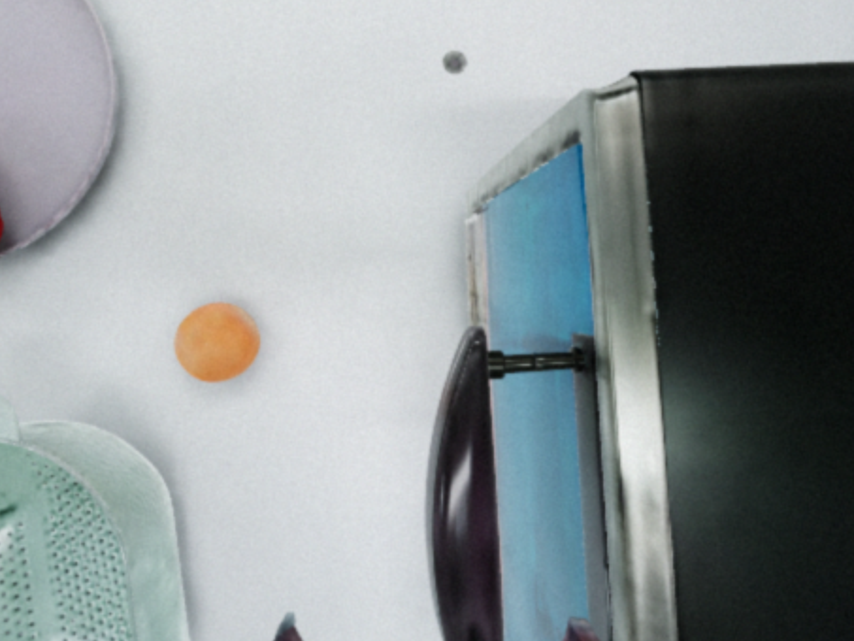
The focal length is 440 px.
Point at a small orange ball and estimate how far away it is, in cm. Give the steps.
Pixel: (236, 345)
Endpoints: (200, 307), (234, 376)
Span in the image = √((234 - 200)² + (376 - 307)²) = 77 px
Actual span ≈ 5.6 cm
Depth = focal length × actual span / span in the image = 440 × 5.6 / 77 = 32.0 cm
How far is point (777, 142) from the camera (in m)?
0.15
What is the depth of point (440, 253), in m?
0.36
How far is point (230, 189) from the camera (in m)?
0.36
